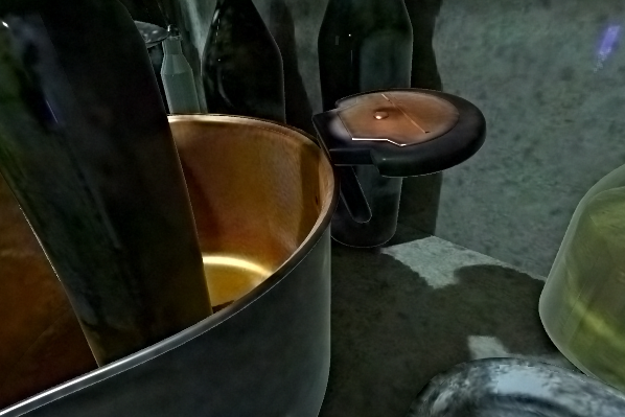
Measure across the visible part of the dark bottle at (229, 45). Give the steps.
Real size ≈ 6.8 cm
Endpoints: (204, 47), (276, 43)
Apparent size = √((276 − 204)² + (47 − 43)²) = 72 px
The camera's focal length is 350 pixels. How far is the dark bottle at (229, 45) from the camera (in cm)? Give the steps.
Distance from the camera = focal length × real size ÷ apparent size = 350 × 6.8 ÷ 72 = 33.1 cm
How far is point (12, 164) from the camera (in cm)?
13.5
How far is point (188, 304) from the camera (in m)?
0.195
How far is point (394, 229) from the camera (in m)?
0.318
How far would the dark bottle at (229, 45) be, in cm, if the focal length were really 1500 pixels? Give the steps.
Distance from the camera = focal length × real size ÷ apparent size = 1500 × 6.8 ÷ 72 = 141.7 cm
